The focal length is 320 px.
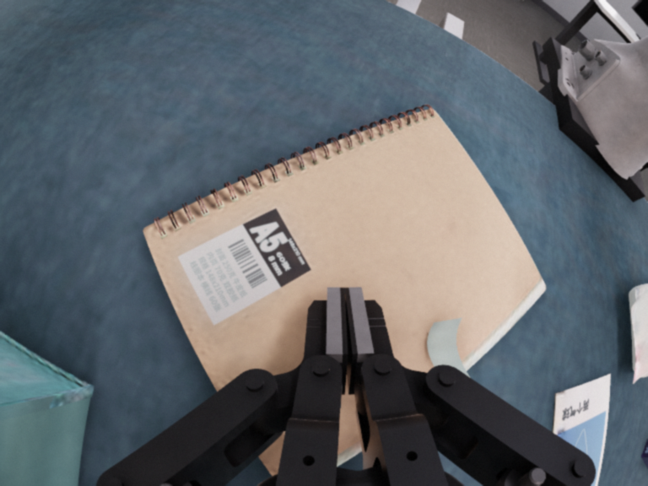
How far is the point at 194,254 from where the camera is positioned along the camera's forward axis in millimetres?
148

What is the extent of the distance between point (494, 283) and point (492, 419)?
0.431 ft

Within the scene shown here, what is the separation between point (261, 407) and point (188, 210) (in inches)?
4.27

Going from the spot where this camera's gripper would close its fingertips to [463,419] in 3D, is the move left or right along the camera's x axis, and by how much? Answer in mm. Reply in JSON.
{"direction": "right", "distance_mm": 29}

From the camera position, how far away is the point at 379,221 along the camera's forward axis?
0.17 meters

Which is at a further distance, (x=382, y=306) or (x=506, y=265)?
(x=506, y=265)

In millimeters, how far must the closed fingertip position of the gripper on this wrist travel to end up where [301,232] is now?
56

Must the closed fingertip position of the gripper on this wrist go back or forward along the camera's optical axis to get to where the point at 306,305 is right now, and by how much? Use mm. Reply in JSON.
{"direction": "forward", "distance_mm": 30}

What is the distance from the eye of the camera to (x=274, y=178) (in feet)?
0.55

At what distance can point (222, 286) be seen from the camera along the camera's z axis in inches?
5.78

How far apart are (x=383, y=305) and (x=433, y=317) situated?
3.1 centimetres

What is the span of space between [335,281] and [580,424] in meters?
0.24

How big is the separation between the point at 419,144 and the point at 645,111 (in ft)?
0.92

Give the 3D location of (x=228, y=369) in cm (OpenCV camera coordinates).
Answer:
(-4.5, 5.9, 13.6)

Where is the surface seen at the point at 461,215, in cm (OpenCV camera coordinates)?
(8.7, -1.7, 18.8)

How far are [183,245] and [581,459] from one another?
177 millimetres

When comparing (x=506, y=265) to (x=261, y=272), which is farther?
(x=506, y=265)

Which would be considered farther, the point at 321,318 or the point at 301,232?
the point at 301,232

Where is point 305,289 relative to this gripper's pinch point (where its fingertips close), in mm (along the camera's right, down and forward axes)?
(-17, -6, 32)

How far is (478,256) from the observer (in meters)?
0.18

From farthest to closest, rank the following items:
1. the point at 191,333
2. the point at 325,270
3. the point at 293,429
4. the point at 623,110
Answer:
1. the point at 623,110
2. the point at 325,270
3. the point at 191,333
4. the point at 293,429

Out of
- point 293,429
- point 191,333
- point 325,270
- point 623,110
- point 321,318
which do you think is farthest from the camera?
point 623,110

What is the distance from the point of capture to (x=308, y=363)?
8.7 centimetres

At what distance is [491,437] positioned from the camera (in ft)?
0.20

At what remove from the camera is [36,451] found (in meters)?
0.07

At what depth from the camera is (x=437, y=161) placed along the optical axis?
19.7 cm

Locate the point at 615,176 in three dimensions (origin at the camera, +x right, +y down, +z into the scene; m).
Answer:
(0.358, -0.081, 0.270)
